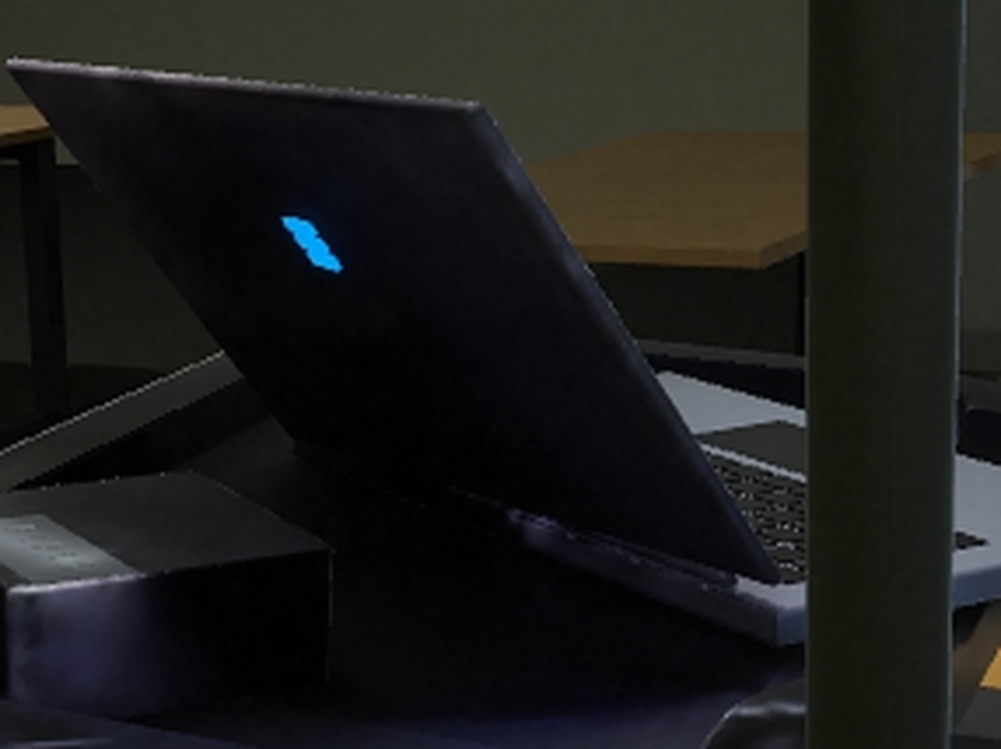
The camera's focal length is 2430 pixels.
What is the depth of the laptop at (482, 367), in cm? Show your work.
Physical span ~ 29.2 cm
Endpoints: (174, 73), (774, 647)
Span in pixels = sqrt((774 - 174)**2 + (647 - 73)**2) = 830 px
Depth = focal length * physical span / span in pixels = 2430 * 29.2 / 830 = 85.5 cm
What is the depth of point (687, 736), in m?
0.775
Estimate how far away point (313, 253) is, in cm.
89.2
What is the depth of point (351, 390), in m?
0.985
